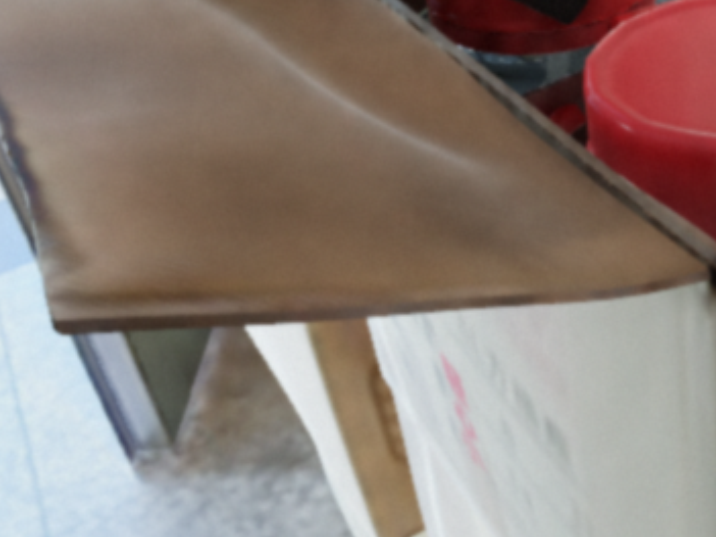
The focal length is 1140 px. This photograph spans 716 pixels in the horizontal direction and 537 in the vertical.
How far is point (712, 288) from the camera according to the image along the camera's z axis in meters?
0.278

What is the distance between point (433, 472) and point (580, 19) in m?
0.340

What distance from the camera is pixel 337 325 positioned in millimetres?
749

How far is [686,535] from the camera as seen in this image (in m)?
0.364

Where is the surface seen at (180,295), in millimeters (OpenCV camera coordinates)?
(-30, 4, 209)

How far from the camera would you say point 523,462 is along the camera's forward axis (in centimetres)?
47.6

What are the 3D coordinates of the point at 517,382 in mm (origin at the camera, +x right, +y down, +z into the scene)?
(61, 43, 439)

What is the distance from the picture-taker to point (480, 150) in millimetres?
329

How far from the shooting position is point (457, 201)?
0.269 m

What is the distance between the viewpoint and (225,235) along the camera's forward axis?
0.226m

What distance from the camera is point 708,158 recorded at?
13.16 inches

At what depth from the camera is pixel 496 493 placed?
0.548 metres

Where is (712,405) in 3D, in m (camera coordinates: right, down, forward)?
(0.097, 0.038, 0.307)
